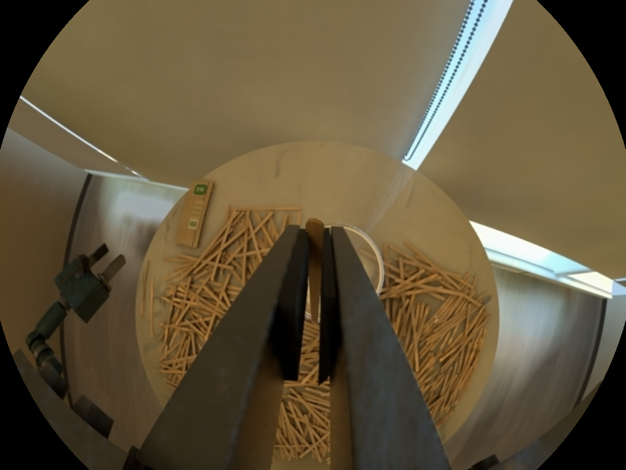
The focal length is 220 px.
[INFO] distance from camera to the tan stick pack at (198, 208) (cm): 40.7
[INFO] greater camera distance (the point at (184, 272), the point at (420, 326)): point at (184, 272)
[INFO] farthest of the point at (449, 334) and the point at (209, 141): point at (209, 141)
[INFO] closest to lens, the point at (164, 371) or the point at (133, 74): point at (133, 74)
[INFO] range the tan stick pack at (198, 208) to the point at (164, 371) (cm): 36.4
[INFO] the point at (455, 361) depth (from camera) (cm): 31.1
